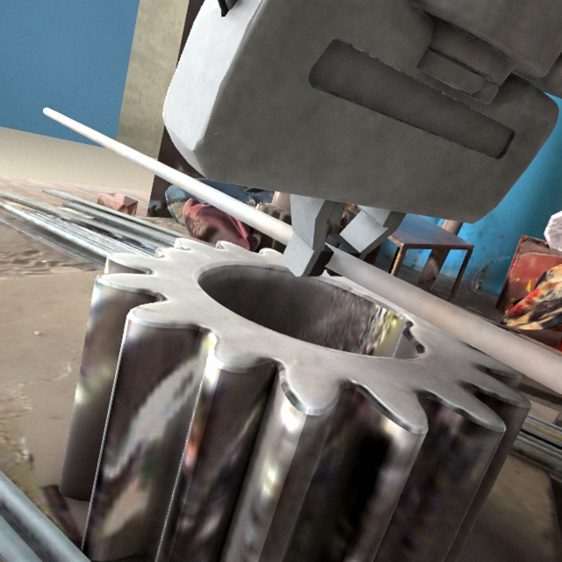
Would the steel bar located at [167, 238] be farther from the viewpoint than the low steel stool located at [420, 234]? No
How far into the scene is pixel [519, 119], counting from the camera? No need to be exact. Reply in plain English. It's roughly 0.22 m from the lens.
Estimate the camera's range to the long grey rod located at [450, 318]. No need to be exact. Reply in plain English. The depth is 0.18 m.
Taking depth into account, what's the distance between the low steel stool located at [420, 234] and the steel bar located at [167, 238]? No need to be exact. Reply in plain English. Looks like 0.55 m.
How far is pixel [417, 166] to the long grey rod located at [450, 318]? No need to be exact. Reply in plain English. About 0.07 m, straight-line.
In terms of distance to the camera, which is greater: pixel [130, 473] or pixel [48, 222]? Reply in plain English. Farther: pixel [48, 222]
Let me know the depth of pixel [417, 166]. No need to be exact. Reply in plain English. That's 0.20 m.
Give me the range from the camera to pixel [399, 124]. No need to be exact. Reply in plain English. It's roughly 0.18 m from the lens.
